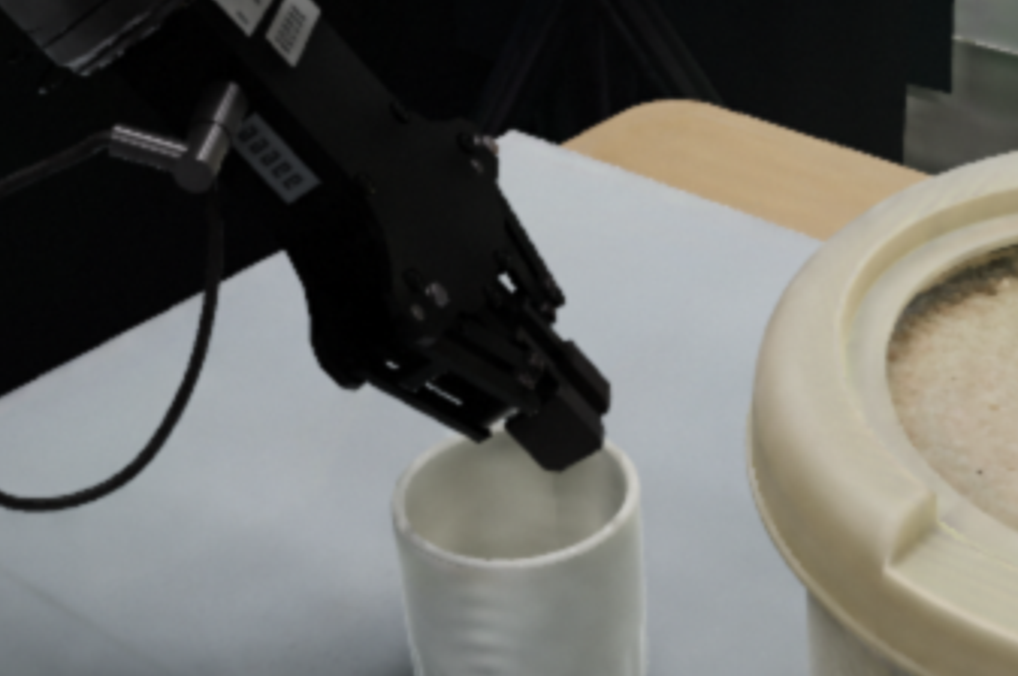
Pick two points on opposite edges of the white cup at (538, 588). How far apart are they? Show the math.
Real span ≈ 6.1 cm
Opposite edges: (402, 598), (643, 581)
Span in pixels = √((643 - 402)² + (598 - 581)²) = 242 px
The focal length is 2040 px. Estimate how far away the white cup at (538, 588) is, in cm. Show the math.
Depth = focal length · real span / span in pixels = 2040 · 6.1 / 242 = 51.4 cm
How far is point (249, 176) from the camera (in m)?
0.457
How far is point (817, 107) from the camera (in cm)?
176.8
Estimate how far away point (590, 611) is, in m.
0.509
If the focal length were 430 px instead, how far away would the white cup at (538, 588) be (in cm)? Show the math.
Depth = focal length · real span / span in pixels = 430 · 6.1 / 242 = 10.8 cm
